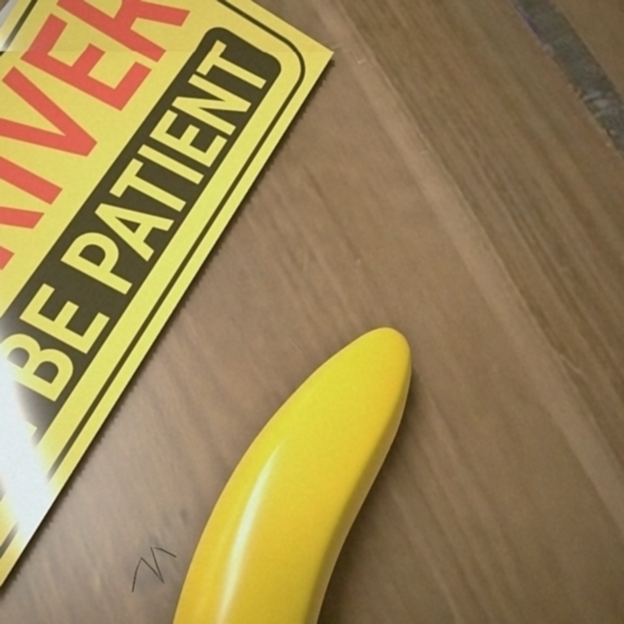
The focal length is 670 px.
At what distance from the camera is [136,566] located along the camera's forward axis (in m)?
0.184

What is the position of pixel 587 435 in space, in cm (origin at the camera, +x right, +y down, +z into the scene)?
(8.7, 3.9, 21.2)

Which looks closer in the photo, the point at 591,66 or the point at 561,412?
the point at 561,412

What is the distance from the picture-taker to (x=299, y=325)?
8.34 inches

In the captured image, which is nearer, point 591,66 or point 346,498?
point 346,498

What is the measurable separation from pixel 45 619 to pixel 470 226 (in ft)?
0.576

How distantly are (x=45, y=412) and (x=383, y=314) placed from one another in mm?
106

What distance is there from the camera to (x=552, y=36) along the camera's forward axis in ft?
0.863

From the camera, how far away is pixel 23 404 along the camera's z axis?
7.48 inches

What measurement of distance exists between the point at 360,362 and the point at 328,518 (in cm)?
4.2

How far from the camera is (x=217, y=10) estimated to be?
23.6cm

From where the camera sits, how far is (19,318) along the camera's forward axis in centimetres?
19.7

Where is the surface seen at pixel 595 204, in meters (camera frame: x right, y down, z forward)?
(0.102, -0.039, 0.241)

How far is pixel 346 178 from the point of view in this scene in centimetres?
23.1

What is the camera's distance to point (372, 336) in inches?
7.46

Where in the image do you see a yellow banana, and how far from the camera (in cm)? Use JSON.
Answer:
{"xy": [240, 548], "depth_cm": 15.6}

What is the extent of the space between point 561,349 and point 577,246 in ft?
0.128
